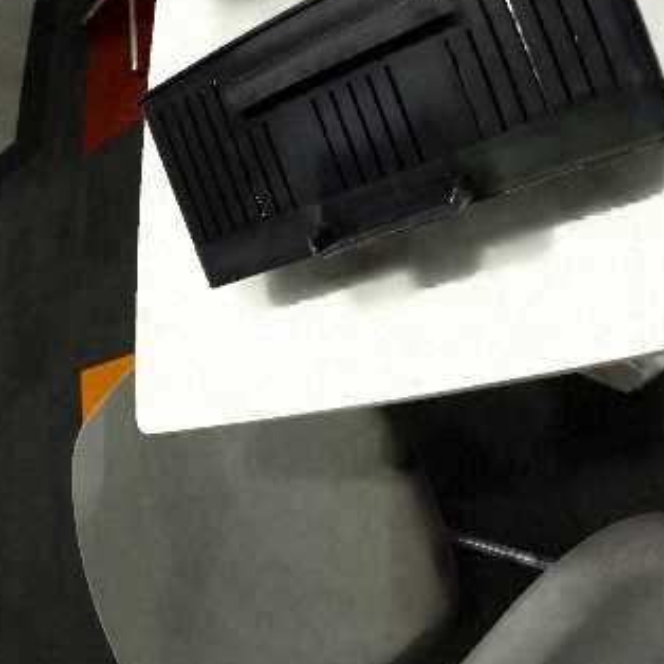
**If I drew a straight line from the black cutlery box @ (407, 49) to the footstool @ (206, 614), how long would it be? Give it in m.**
0.67 m

**Now determine: pixel (288, 142) or the black cutlery box @ (407, 49), which is farther from the camera?**
pixel (288, 142)

**distance pixel (242, 622) and pixel (108, 451)
Give it in m.**
0.30 m

**Guess how far the footstool @ (206, 614) is from the lens. Give it in m.**
0.75 m

